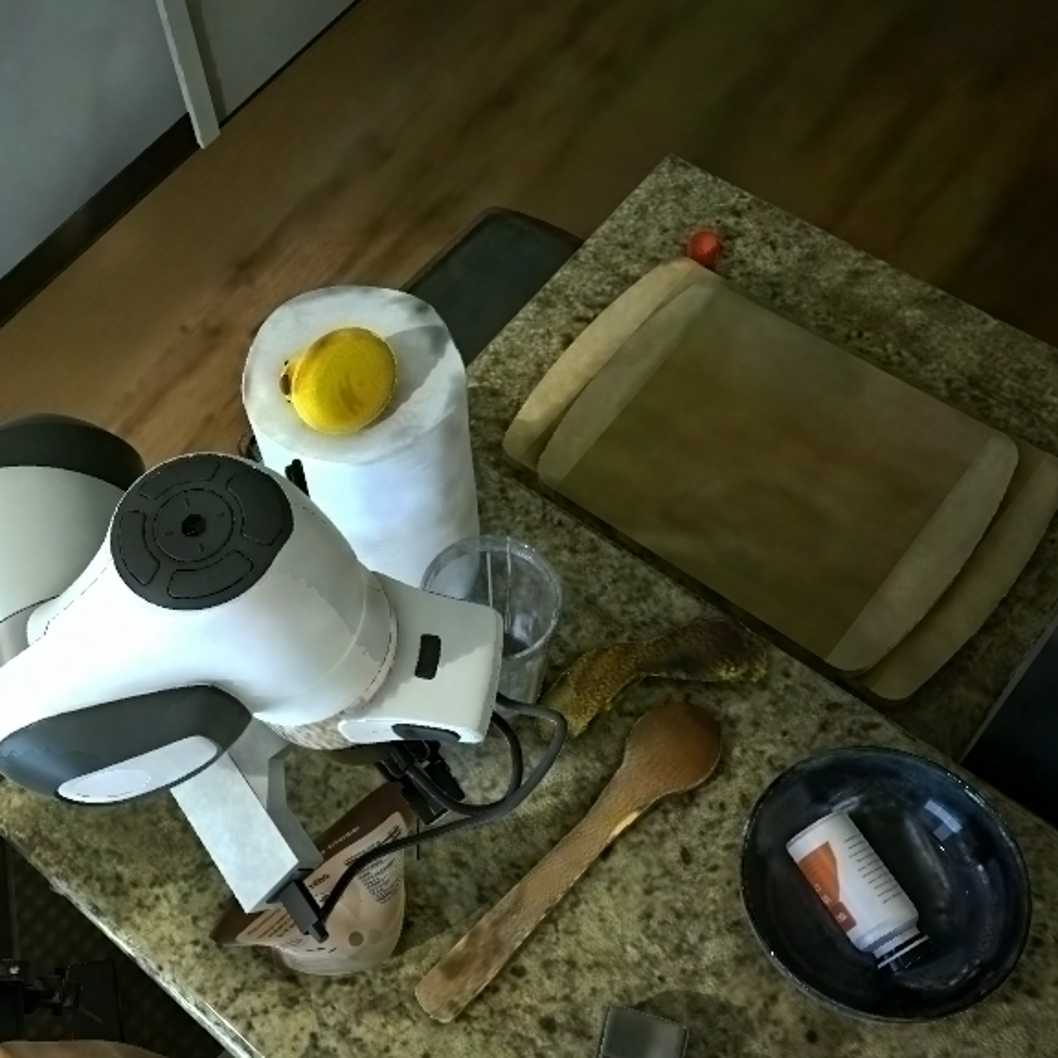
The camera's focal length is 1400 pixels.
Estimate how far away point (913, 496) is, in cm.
123.3
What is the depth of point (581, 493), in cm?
127.6
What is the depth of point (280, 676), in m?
0.58
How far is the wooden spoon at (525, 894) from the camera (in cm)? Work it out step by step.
Physical size ≈ 30.5 cm
Opposite edges: (418, 1002), (708, 712)
Apparent size = √((708 - 418)² + (1002 - 712)²) = 410 px
Distance from the camera = focal length × physical size / apparent size = 1400 × 30.5 / 410 = 104.1 cm
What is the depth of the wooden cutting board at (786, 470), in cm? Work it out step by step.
Physical size ≈ 36.3 cm
Opposite edges: (609, 359), (955, 577)
Apparent size = √((955 - 609)² + (577 - 359)²) = 409 px
Distance from the camera = focal length × physical size / apparent size = 1400 × 36.3 / 409 = 124.3 cm
